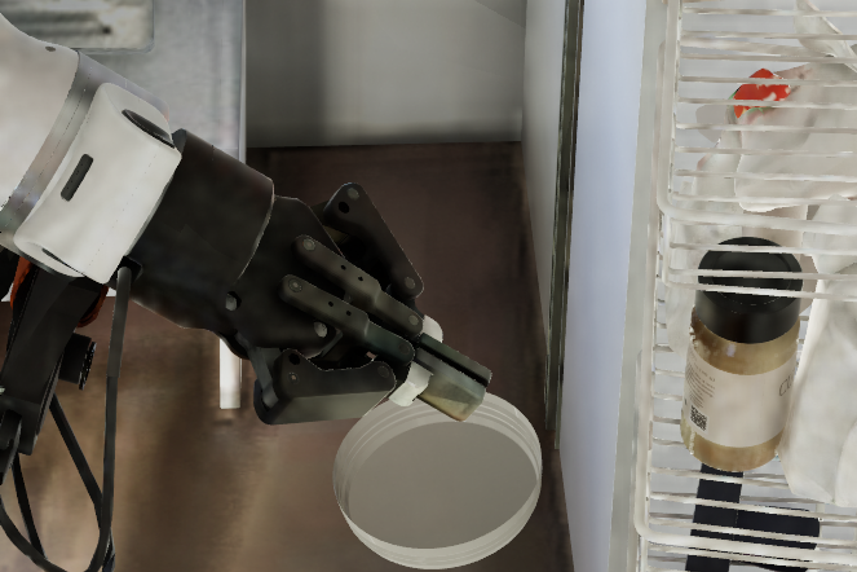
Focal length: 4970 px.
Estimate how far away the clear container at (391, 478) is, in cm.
215.0
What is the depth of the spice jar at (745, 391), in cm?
207.8
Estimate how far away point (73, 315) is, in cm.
214.4
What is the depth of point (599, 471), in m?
3.467
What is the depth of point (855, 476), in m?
2.065
